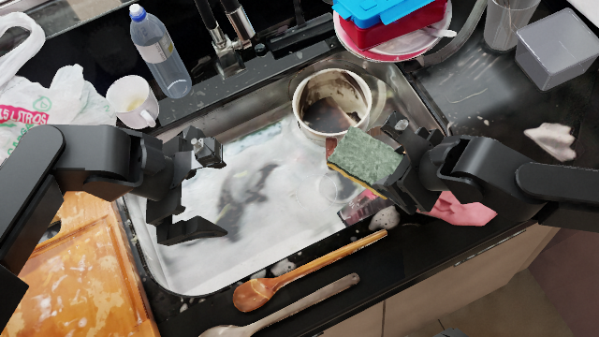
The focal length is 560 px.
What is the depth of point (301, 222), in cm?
104.7
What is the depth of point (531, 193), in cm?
63.8
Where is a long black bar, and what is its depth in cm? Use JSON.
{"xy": [320, 31], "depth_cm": 109.6}
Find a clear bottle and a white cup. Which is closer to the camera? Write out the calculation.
Clear bottle: at (166, 57), depth ≈ 97.3 cm
White cup: at (138, 96), depth ≈ 108.0 cm
Compare the depths: 97.3 < 108.0
Answer: clear bottle
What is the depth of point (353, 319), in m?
1.069
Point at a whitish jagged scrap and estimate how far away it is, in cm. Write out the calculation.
Position in the image: (561, 145)
Edge pixels: (542, 124), (581, 153)
Size in the image = sqrt((581 - 542)^2 + (153 - 124)^2) = 49 px
Real size ≈ 7.8 cm
Distance = focal length * real size / size in the image = 560 * 7.8 / 49 = 89.1 cm
